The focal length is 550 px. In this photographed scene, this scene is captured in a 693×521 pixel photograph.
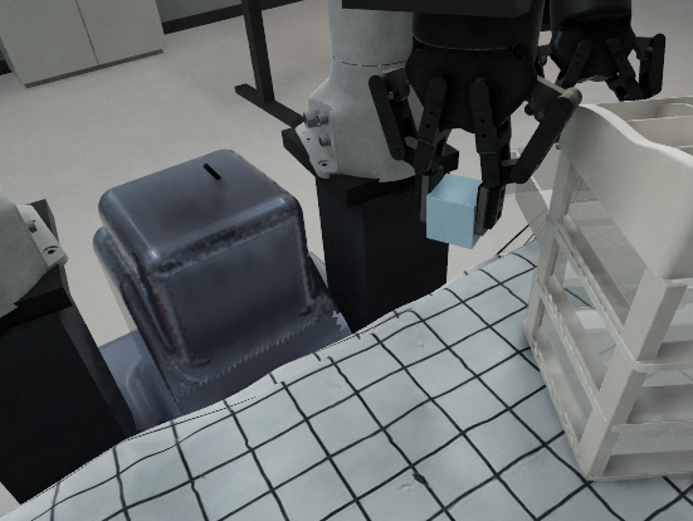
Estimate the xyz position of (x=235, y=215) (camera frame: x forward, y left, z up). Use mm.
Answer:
(632, 128, 51)

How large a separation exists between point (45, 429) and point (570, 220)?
603 mm

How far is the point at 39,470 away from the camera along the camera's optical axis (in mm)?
656

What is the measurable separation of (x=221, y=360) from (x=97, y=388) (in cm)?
14.6

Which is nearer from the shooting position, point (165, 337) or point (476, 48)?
point (476, 48)

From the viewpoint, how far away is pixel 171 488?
1.302ft

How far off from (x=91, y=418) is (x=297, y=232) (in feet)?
1.093

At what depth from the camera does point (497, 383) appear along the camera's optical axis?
45.7cm

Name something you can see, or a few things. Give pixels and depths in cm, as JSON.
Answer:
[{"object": "light blue cube", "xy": [445, 208], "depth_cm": 37.9}]

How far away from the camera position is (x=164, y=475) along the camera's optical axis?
0.404 meters

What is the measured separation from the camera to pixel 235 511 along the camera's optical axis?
383 millimetres

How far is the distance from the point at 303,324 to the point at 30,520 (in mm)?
406

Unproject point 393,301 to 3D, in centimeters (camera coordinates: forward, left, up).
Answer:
(80.9, -6.9, -6.1)

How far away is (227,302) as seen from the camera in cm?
65.8

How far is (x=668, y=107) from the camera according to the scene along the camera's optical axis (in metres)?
0.364

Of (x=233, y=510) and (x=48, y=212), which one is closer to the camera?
(x=233, y=510)

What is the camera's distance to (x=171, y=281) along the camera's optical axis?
597 mm

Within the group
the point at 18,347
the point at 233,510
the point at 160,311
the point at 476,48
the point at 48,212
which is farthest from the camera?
the point at 48,212
